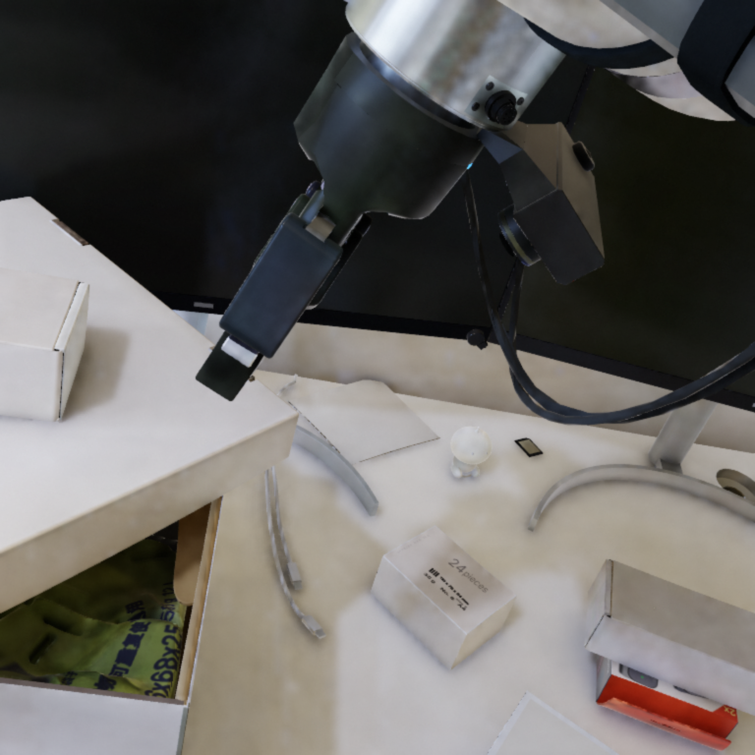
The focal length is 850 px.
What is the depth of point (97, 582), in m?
0.58
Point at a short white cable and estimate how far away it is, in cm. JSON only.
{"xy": [319, 632], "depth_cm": 77.0}
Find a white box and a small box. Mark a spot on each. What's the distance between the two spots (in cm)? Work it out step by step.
White box: at (640, 616), depth ≈ 77.8 cm
Small box: at (435, 600), depth ≈ 78.8 cm
Offset in the image plane ≈ 18.6 cm
Depth offset = 78.8 - 77.8 = 1.0 cm
Distance = √(offset in the image plane² + depth offset²) = √(18.6² + 1.0²) = 18.6 cm
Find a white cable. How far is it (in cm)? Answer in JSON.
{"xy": [293, 577], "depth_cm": 82.9}
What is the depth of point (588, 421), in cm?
37.8
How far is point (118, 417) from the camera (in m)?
0.51
